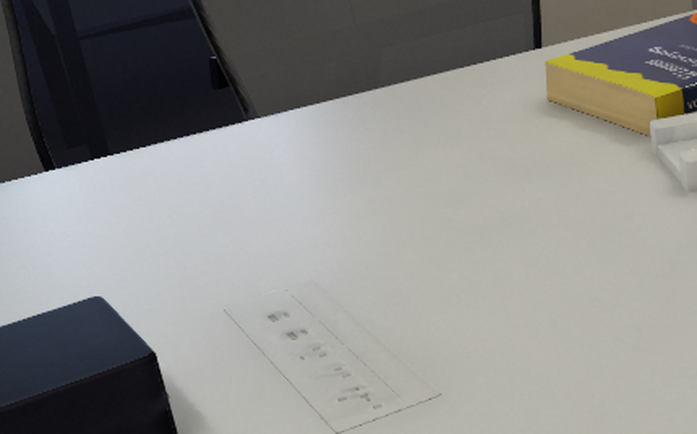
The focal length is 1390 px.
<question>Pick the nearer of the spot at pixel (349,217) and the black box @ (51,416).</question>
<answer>black box @ (51,416)</answer>
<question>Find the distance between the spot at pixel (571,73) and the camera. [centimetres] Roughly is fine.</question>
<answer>133</answer>
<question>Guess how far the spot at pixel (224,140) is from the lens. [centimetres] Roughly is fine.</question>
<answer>144</answer>
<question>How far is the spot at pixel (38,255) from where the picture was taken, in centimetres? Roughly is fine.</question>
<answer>122</answer>
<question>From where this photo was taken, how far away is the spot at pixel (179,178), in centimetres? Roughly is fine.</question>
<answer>135</answer>
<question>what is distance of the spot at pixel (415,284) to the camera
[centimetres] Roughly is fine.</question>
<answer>102</answer>
